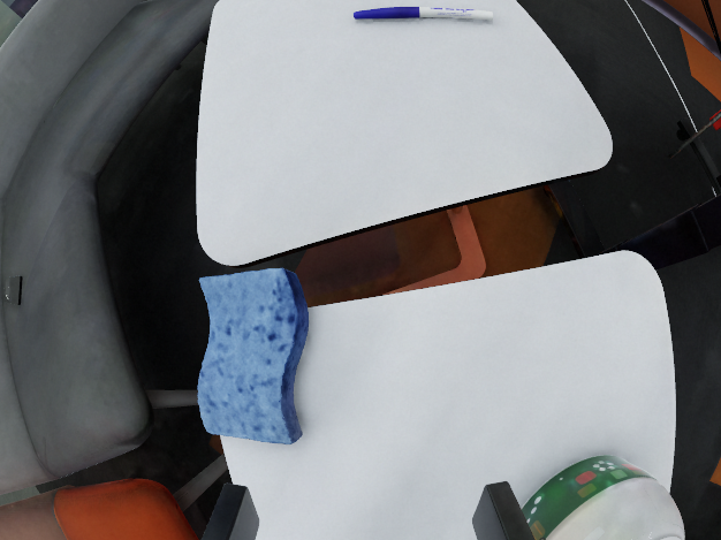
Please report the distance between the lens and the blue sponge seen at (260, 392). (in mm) Its depth is about 180 mm.
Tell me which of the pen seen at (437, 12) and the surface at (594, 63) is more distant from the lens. The surface at (594, 63) is further away.
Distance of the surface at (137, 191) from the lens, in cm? Depth: 104.6 cm.
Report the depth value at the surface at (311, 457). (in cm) About 18.9 cm from the camera.
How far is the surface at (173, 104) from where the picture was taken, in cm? The camera is 111.1 cm from the surface at (173, 104).
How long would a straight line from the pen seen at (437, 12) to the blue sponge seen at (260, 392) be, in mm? 355 mm or so.
